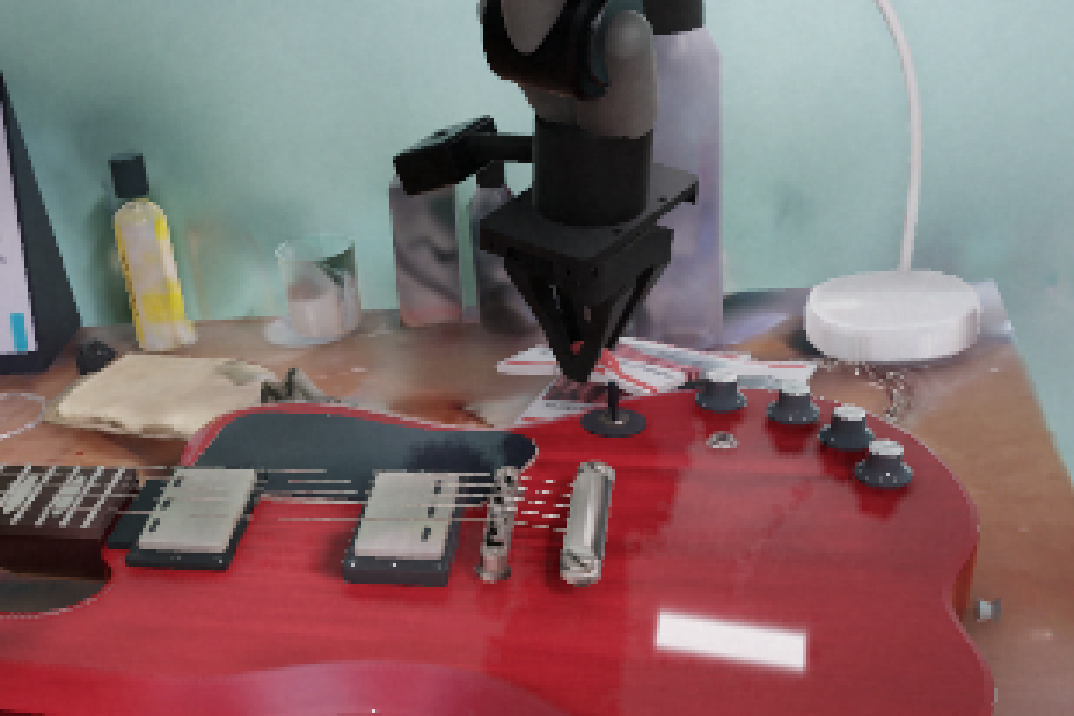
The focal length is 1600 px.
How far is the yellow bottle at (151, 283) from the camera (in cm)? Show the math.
Physical size ~ 9.7 cm
Edge pixels: (135, 201), (165, 350)
Size in the image = sqrt((165 - 135)**2 + (350 - 201)**2) = 152 px
Distance from the camera = focal length * physical size / size in the image = 1600 * 9.7 / 152 = 102.1 cm
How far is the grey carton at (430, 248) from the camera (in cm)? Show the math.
Physical size ~ 4.3 cm
Edge pixels: (393, 251), (461, 246)
Size in the image = sqrt((461 - 393)**2 + (251 - 246)**2) = 68 px
Distance from the camera = focal length * physical size / size in the image = 1600 * 4.3 / 68 = 101.2 cm
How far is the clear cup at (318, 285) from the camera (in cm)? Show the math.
Physical size ~ 4.6 cm
Edge pixels: (285, 290), (357, 280)
Size in the image = sqrt((357 - 285)**2 + (290 - 280)**2) = 73 px
Distance from the camera = focal length * physical size / size in the image = 1600 * 4.6 / 73 = 100.8 cm
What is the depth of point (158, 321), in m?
1.04
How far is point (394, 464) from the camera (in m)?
0.74
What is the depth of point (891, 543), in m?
0.66
